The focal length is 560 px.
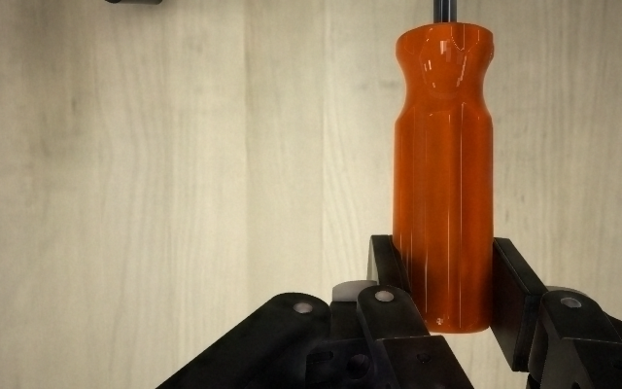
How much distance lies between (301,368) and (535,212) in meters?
0.220

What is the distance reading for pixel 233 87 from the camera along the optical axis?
30.2cm

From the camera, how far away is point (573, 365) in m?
0.100

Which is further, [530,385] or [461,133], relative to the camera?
[461,133]

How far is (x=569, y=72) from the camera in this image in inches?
11.07

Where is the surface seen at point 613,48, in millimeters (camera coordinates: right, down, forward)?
(151, -73, 277)

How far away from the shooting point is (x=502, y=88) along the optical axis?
0.939 feet

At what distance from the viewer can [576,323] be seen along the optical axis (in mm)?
114

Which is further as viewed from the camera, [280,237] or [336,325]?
[280,237]

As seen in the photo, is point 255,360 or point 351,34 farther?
point 351,34

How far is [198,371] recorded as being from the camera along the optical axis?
0.318 feet

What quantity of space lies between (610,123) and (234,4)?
0.204 meters

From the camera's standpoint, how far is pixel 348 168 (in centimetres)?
30.1

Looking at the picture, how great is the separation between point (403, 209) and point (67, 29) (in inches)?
9.48

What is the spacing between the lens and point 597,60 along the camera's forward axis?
10.98 inches

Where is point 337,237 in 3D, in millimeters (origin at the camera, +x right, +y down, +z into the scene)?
(15, 24, 308)

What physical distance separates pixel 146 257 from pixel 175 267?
0.018 m
